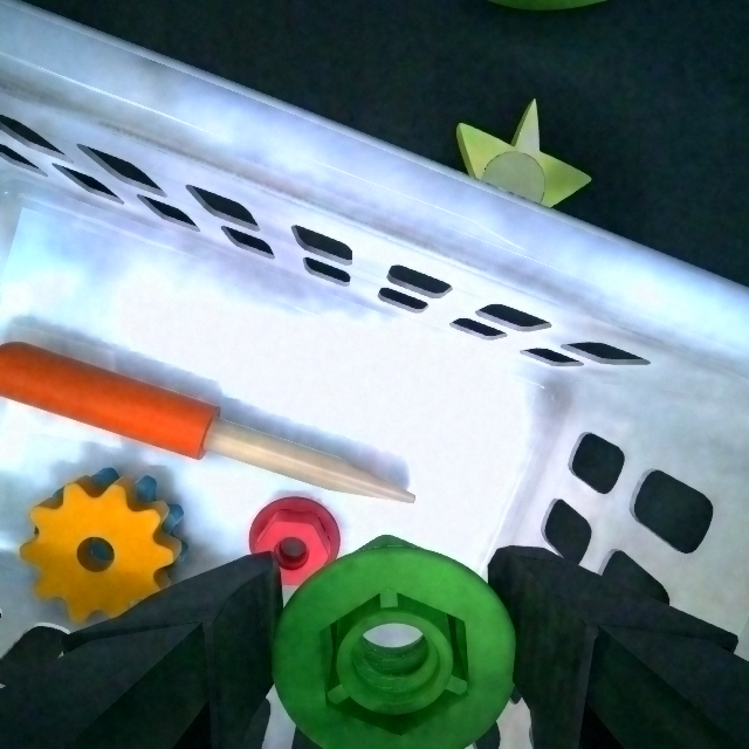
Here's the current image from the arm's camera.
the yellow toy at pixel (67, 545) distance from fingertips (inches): 6.0
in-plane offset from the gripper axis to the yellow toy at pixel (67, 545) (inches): left: 4.3 / down: 1.5
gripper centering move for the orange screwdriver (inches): left: 2.5 / up: 0.0
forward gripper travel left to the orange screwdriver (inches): 3.9
